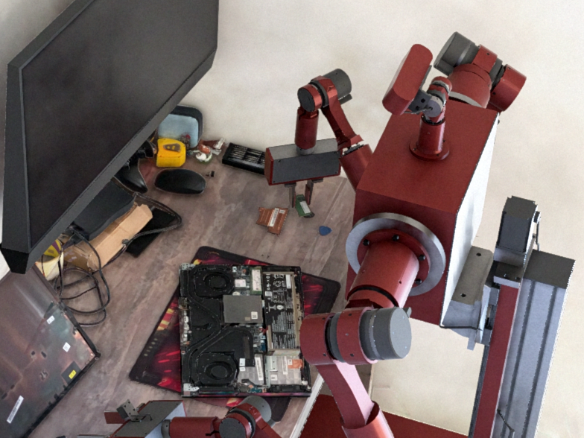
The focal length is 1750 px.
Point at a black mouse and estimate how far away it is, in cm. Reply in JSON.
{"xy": [178, 184], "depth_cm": 386.4}
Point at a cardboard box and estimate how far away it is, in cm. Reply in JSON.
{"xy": [124, 223], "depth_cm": 373.8}
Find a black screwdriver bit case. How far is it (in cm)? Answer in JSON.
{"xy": [255, 156], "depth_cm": 395.4}
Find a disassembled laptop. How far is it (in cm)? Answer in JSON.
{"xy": [243, 371], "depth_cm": 343.5}
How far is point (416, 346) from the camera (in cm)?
417.4
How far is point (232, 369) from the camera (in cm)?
343.9
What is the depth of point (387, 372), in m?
4.261
